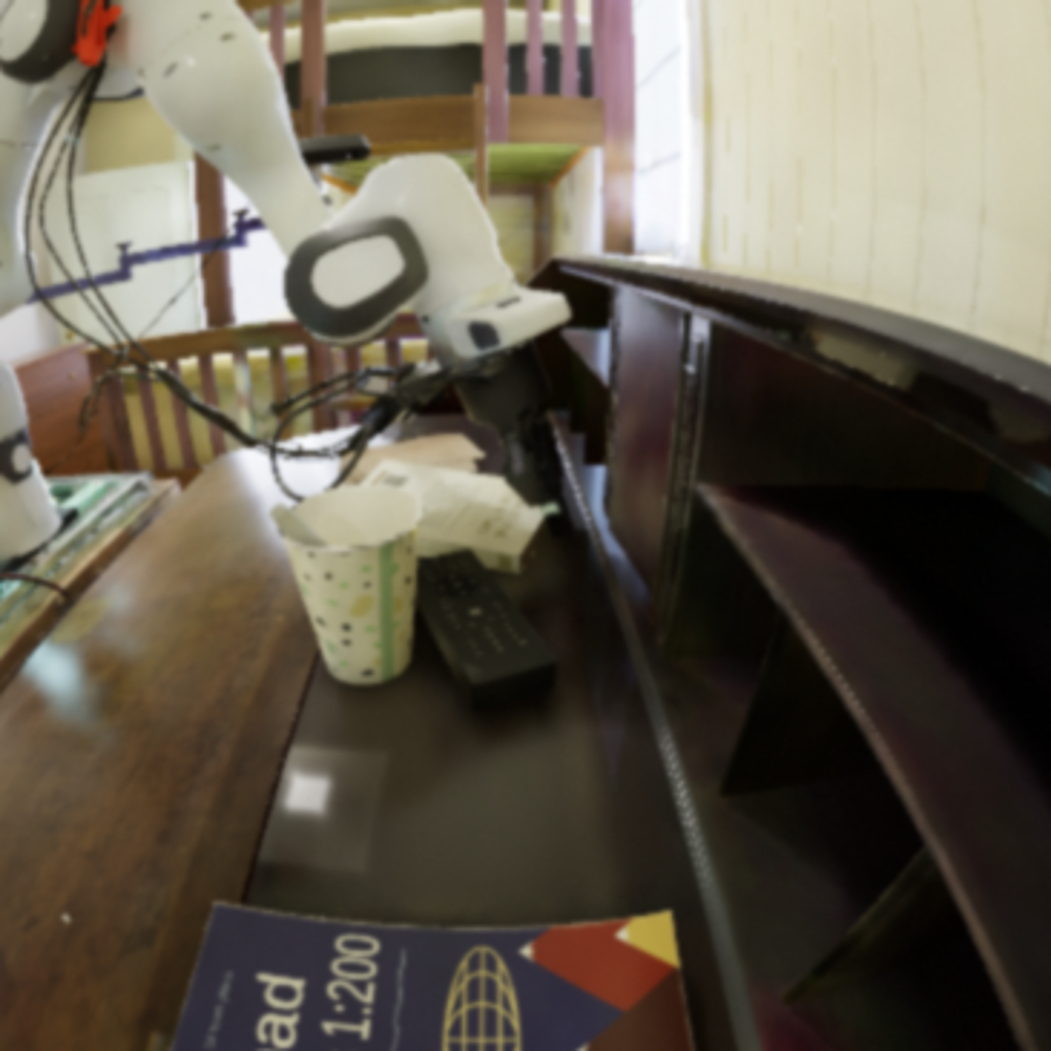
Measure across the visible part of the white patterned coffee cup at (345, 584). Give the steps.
True span ~ 12.7 cm
Endpoints: (337, 677), (354, 485)
Span in pixels = sqrt((354 - 337)**2 + (677 - 485)**2) = 193 px
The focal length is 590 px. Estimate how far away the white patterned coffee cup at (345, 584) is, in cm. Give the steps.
Depth = focal length * true span / span in pixels = 590 * 12.7 / 193 = 38.8 cm
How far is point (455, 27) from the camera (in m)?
1.01
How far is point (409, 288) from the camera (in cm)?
41.0
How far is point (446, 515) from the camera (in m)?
0.55
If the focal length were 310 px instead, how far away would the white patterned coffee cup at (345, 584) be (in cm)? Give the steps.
Depth = focal length * true span / span in pixels = 310 * 12.7 / 193 = 20.4 cm
